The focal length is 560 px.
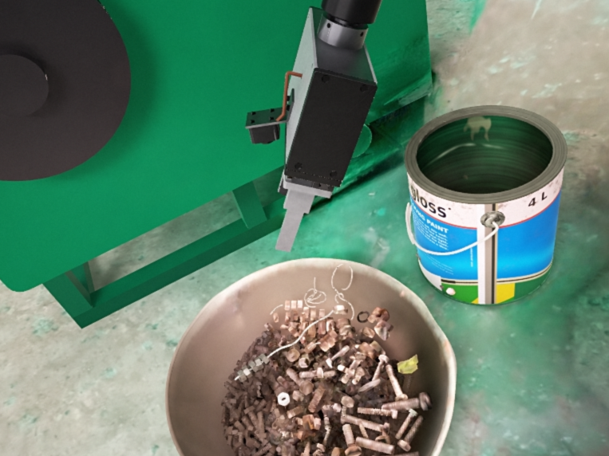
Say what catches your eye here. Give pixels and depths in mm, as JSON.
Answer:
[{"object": "heaped hardware", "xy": [243, 448], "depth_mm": 651}]

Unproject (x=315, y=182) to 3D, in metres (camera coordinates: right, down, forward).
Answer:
(0.008, -0.034, 0.413)

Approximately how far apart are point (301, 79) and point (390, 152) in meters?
0.574

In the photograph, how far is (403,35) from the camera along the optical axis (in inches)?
28.15

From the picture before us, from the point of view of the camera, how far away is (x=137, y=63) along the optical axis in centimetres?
58.8

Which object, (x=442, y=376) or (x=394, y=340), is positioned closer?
(x=442, y=376)

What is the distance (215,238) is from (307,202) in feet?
1.635

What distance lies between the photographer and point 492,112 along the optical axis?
2.400 ft

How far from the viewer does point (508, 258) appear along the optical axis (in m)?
0.689

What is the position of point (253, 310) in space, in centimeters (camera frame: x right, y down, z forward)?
(-7.1, 11.5, 76.9)

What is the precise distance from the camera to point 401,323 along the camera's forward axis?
710 millimetres

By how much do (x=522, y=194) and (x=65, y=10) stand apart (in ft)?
1.637

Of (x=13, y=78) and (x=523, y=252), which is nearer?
(x=13, y=78)

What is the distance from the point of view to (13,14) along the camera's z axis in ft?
1.590

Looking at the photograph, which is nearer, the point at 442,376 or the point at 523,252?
the point at 442,376

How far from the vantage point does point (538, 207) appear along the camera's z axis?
2.113 ft

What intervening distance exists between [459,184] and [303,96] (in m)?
0.506

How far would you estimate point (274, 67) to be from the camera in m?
0.662
